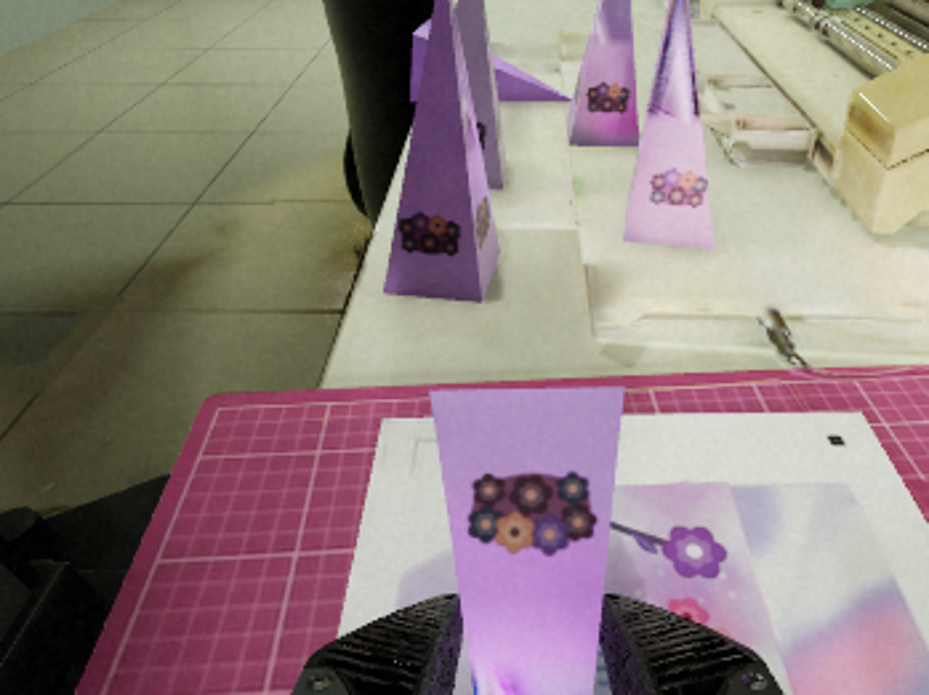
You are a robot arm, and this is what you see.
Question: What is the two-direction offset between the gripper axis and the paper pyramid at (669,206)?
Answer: 90 millimetres to the right / 140 millimetres up

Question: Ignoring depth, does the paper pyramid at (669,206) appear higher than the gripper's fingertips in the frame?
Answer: Yes

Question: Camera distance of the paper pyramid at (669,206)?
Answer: About 374 millimetres

